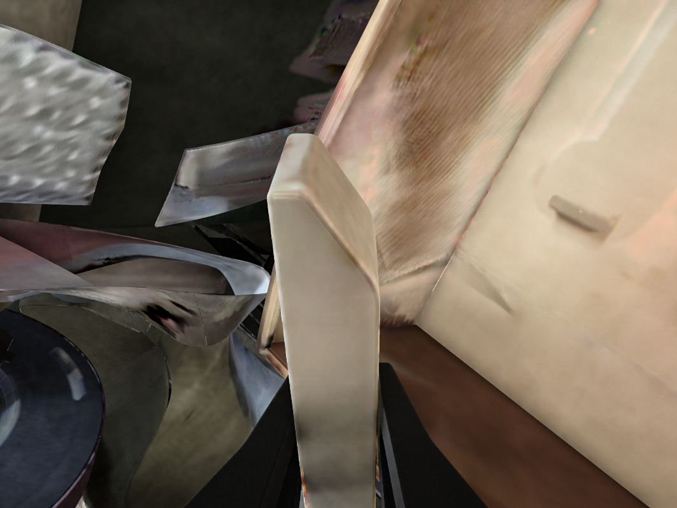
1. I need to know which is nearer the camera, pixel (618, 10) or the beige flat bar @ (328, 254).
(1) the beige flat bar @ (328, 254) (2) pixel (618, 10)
(1)
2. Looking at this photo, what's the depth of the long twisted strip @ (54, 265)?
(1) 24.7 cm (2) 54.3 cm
(1)
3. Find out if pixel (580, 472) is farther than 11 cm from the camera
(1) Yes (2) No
(1)
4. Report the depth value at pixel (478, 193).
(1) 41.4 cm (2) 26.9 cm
(2)
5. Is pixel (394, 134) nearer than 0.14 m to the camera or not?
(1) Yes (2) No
(2)
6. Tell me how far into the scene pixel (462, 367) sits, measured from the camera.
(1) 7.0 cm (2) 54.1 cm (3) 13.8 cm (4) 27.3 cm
(4)
